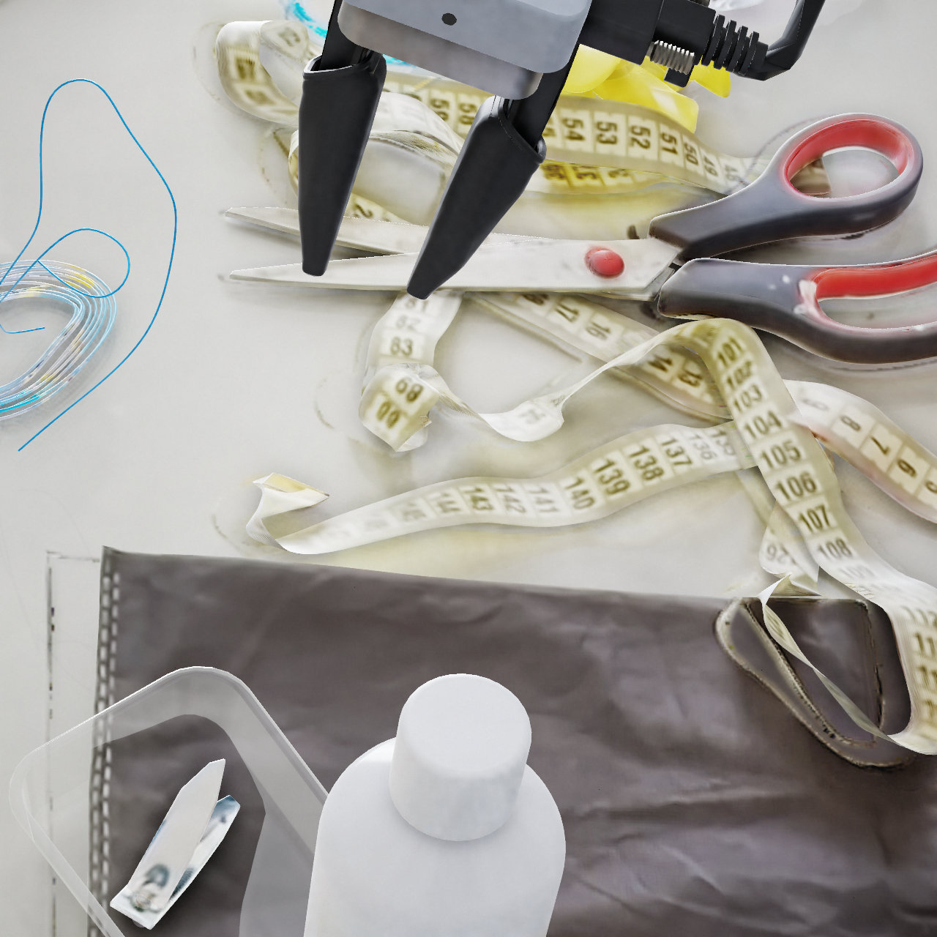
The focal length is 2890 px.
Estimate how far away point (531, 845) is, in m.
0.558
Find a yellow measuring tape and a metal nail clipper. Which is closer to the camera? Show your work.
Yellow measuring tape: at (407, 335), depth ≈ 81.8 cm
Metal nail clipper: at (146, 904), depth ≈ 67.9 cm
Depths: 67.9 < 81.8
Closer: metal nail clipper
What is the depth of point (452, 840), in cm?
55.0
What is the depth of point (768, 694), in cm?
75.6
